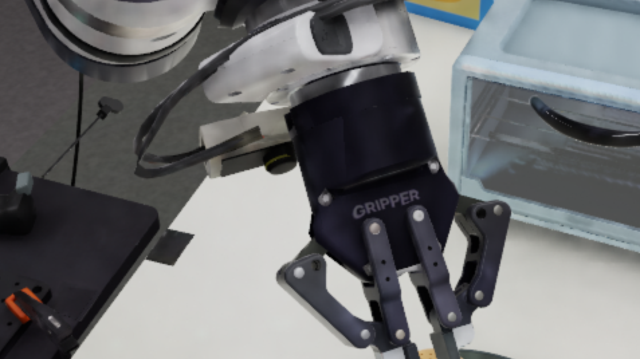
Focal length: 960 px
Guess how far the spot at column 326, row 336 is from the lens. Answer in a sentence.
It's roughly 909 mm from the lens.
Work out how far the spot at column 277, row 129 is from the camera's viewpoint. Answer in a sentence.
I'd say 565 mm.
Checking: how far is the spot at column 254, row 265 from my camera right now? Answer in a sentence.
It's about 986 mm away.
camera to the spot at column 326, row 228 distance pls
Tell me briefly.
Maybe 501 mm.
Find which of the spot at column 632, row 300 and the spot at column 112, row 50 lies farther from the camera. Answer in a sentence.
The spot at column 632, row 300 is farther.
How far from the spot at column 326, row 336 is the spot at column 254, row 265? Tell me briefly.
Around 123 mm.
